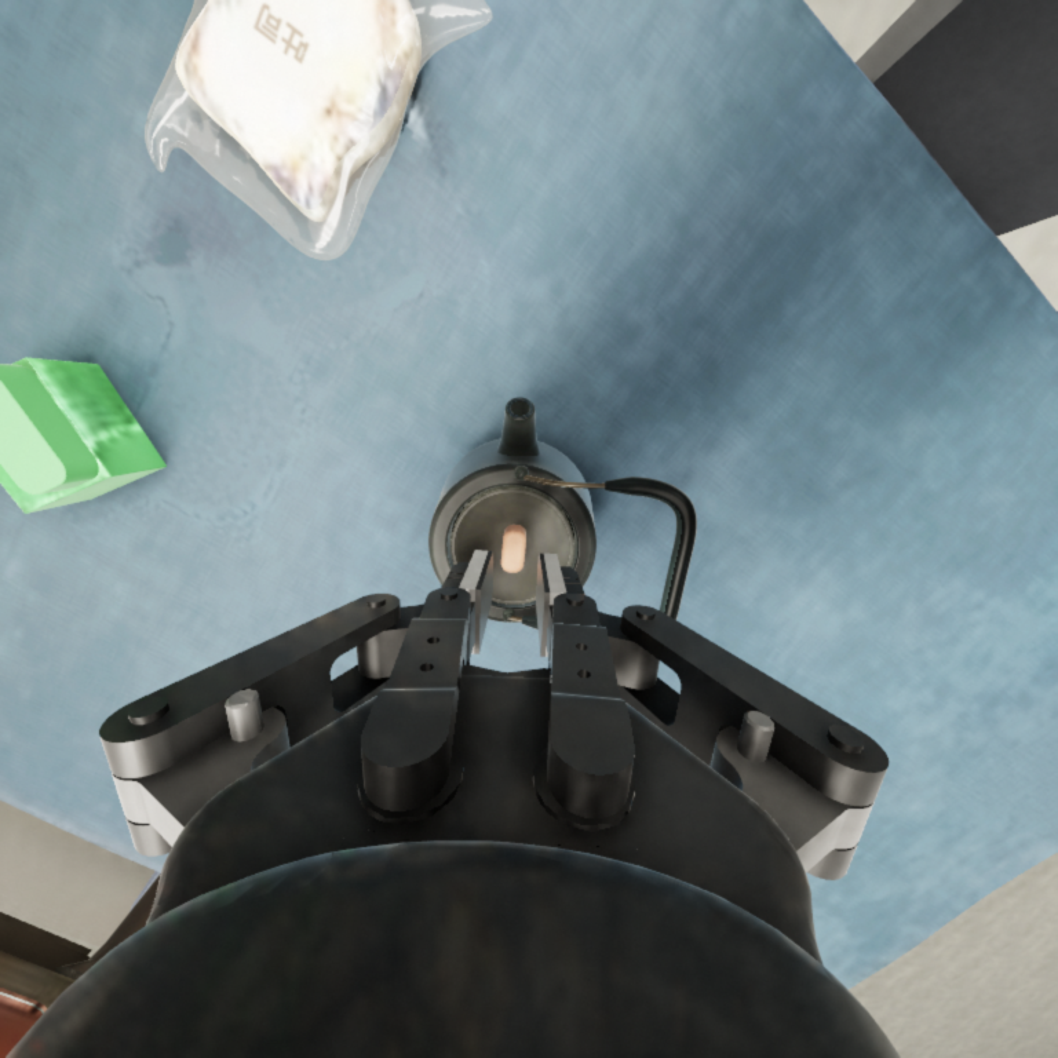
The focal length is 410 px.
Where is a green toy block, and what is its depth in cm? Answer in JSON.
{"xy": [57, 436], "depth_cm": 19.7}
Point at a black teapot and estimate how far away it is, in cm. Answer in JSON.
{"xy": [522, 466], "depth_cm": 17.9}
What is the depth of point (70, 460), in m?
0.198
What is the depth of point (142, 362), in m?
0.230
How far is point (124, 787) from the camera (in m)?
0.066
